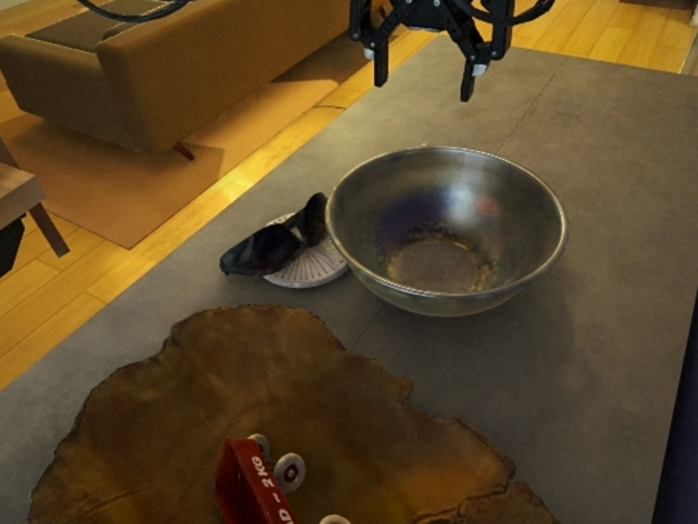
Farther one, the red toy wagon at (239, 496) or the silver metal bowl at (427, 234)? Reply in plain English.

It's the silver metal bowl.

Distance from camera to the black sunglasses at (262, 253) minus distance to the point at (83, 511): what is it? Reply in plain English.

Around 17.0 centimeters, I think.

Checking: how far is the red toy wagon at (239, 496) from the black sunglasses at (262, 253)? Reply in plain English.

My estimate is 20.9 centimeters.

